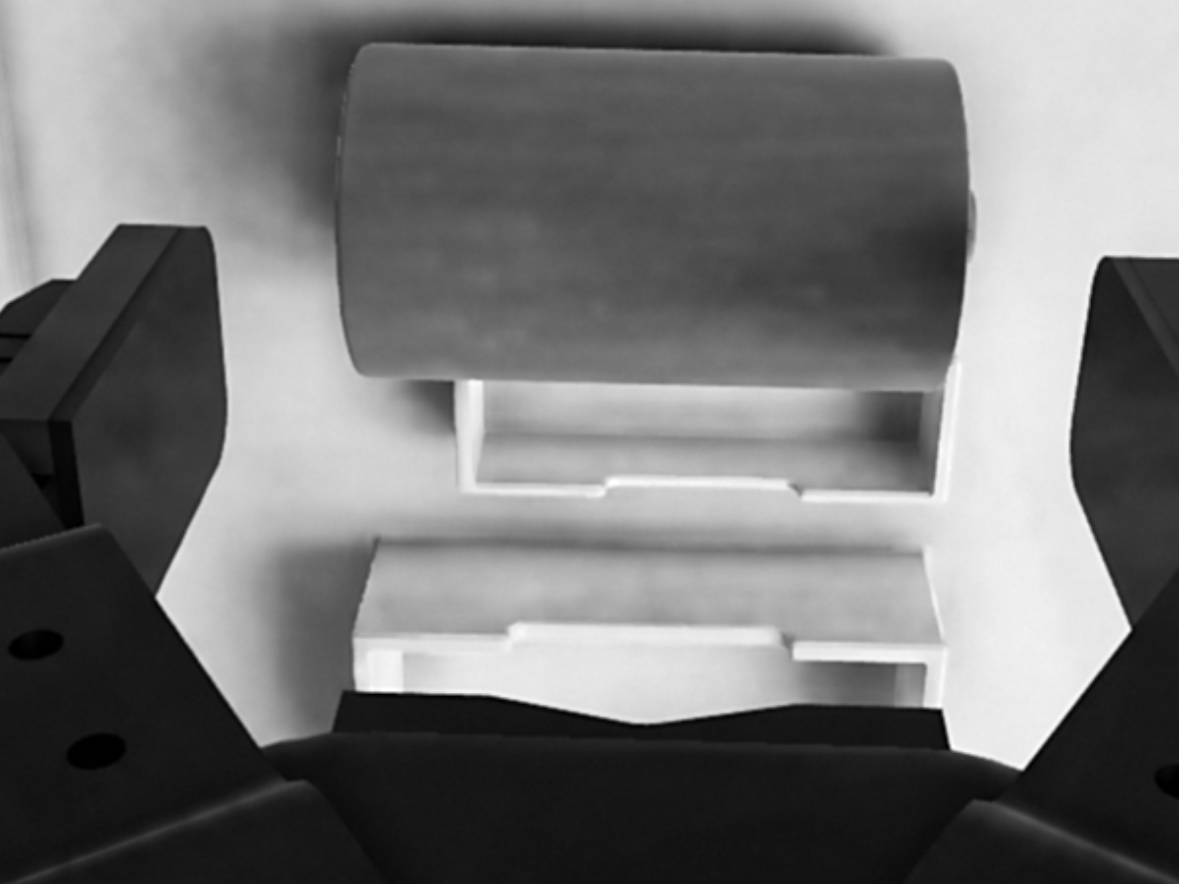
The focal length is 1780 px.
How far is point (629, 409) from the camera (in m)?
0.205
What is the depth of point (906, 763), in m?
0.086
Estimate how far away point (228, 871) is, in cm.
6.6
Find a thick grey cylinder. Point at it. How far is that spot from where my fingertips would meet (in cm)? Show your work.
Where the fingertips would meet: at (652, 333), depth ≈ 15.5 cm
Thick grey cylinder: at (739, 260), depth ≈ 16.1 cm
Forward = object depth − fingertip depth = 16.1 − 15.5 = 0.6 cm
Right of the fingertips ≈ 0.8 cm
Down from the fingertips ≈ -0.7 cm
Total distance = √(forward² + right² + down²) = √(0.6² + 0.8² + (-0.7)²) = 1.2 cm
